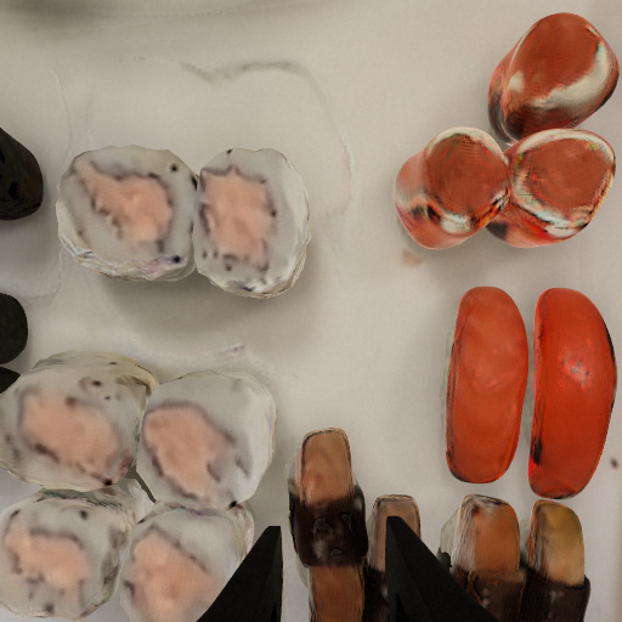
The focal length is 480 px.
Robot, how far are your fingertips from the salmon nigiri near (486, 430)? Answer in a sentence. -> I'd put it at 6.8 cm.
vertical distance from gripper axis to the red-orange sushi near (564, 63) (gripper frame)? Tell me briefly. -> Estimate: 11.0 cm up.
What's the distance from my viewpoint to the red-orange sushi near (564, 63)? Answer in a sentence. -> The depth is 14.7 cm.
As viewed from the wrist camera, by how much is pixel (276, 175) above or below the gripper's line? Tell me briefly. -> Target offset 7.8 cm up.
